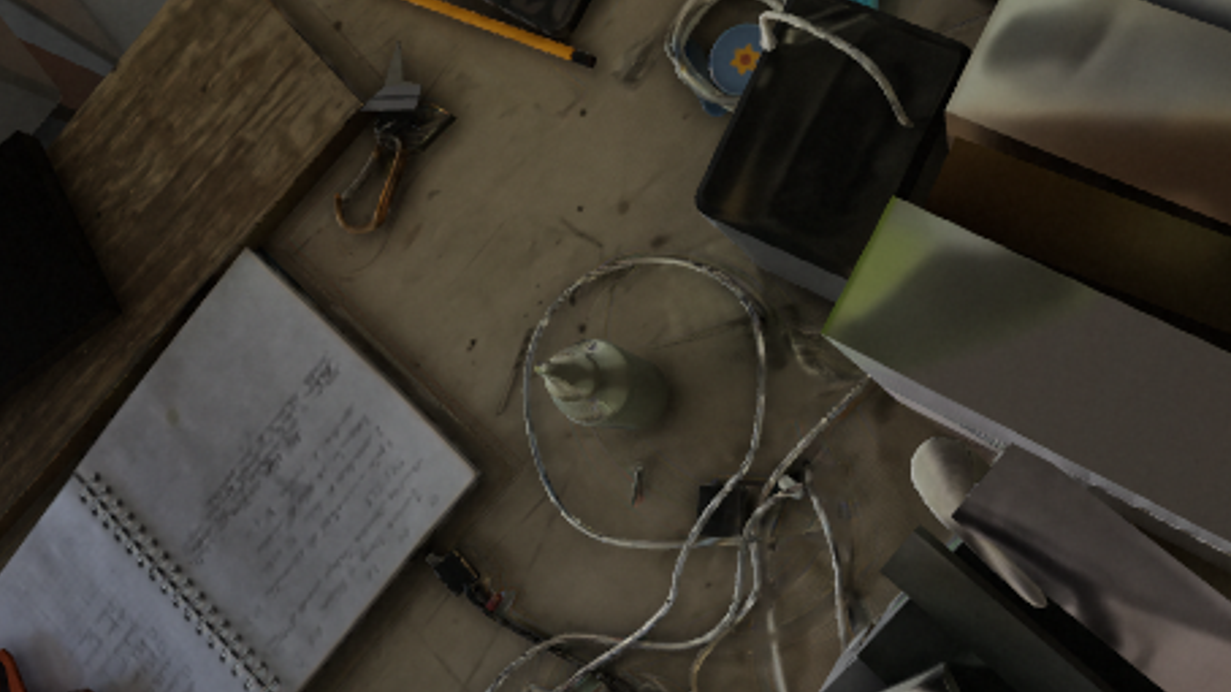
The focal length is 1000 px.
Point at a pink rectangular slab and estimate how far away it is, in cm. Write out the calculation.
Location: (1020, 530)
Endpoints: (1114, 648), (1182, 562)
Apparent size = sqrt((1182 - 1114)^2 + (648 - 562)^2) = 110 px
Actual size ≈ 3.5 cm
Depth = focal length * actual size / apparent size = 1000 * 3.5 / 110 = 31.8 cm
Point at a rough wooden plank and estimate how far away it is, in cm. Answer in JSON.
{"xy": [226, 104], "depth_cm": 64.2}
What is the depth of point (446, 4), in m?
0.621
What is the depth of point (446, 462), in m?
0.601
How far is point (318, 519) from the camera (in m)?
0.621
